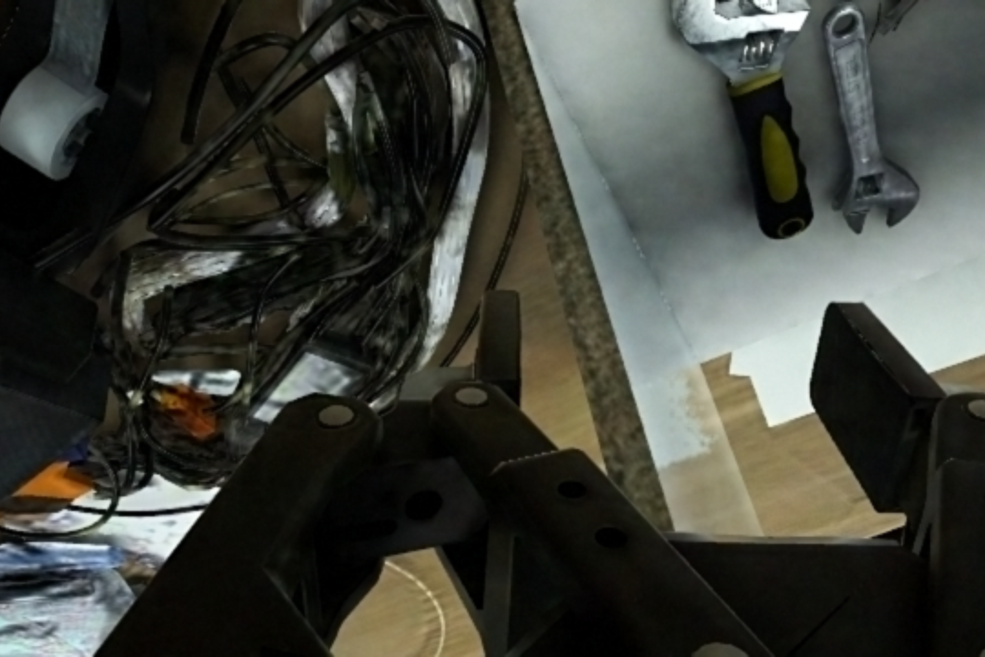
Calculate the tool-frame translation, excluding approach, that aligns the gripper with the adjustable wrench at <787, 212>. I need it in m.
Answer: Move the gripper 0.109 m to the right and 0.070 m down.
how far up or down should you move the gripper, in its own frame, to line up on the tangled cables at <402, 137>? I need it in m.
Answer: You'd move 0.024 m down.
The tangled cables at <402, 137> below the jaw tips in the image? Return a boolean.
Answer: False.
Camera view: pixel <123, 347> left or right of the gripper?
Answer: Left, judging by the image.
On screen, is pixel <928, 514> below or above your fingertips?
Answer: In the image, pixel <928, 514> is below the fingertips.
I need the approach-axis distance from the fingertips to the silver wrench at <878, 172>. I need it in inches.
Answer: 11.2 in in the pointing direction.
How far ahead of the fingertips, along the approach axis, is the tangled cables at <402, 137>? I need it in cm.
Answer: Estimated 23.7 cm.
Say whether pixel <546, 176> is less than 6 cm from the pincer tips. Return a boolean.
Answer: false
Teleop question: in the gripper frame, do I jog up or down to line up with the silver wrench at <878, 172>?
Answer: Shift down.
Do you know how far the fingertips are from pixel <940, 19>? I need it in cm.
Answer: Approximately 30.7 cm.
